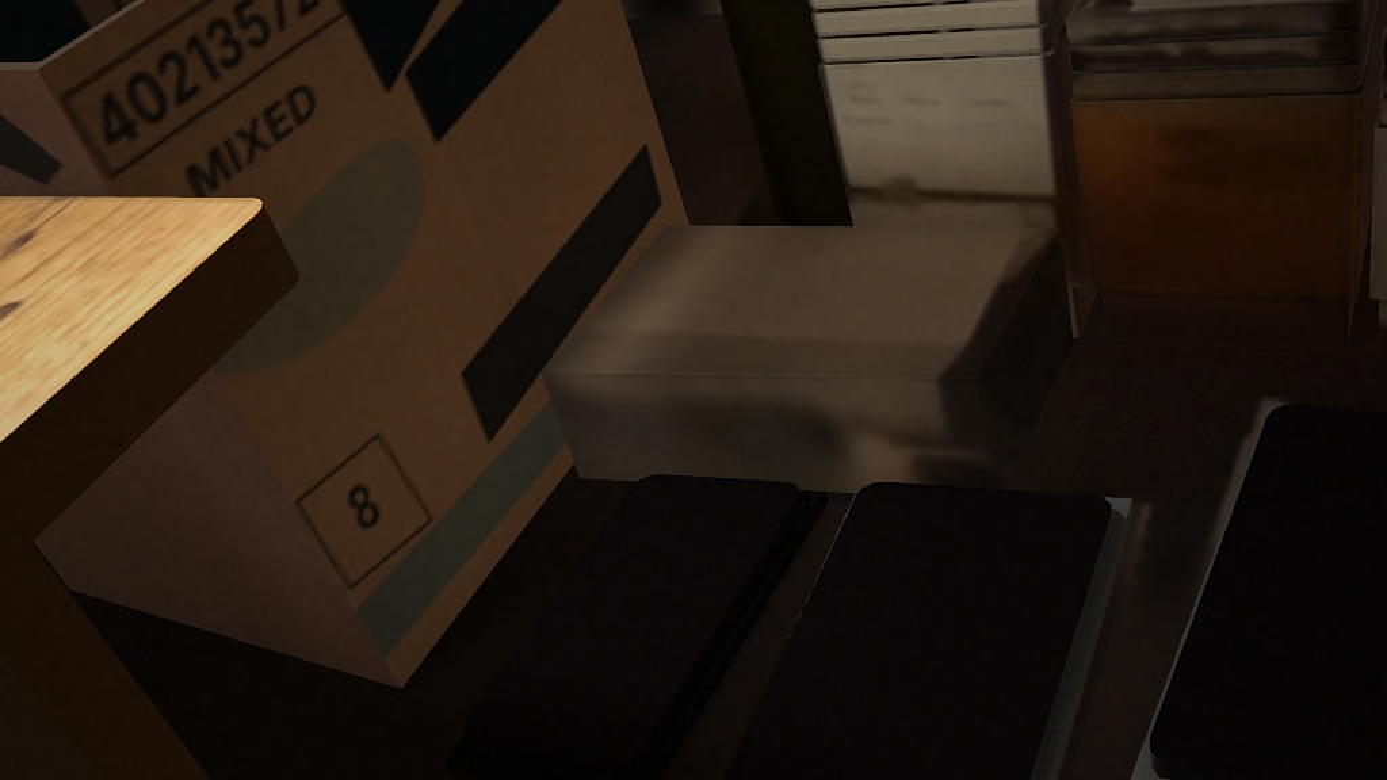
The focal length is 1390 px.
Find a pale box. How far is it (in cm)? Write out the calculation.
Position in the image: (858, 325)
Opposite edges: (551, 359), (1065, 359)
Span in the image = 1065 - 551 = 514 px
Real span ≈ 20.4 cm
Distance = focal length · real span / span in the image = 1390 · 20.4 / 514 = 55.2 cm
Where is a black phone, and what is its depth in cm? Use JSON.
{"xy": [584, 641], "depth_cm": 49.5}
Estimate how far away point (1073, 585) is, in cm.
45.7
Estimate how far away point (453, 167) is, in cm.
51.7
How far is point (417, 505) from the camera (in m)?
0.520
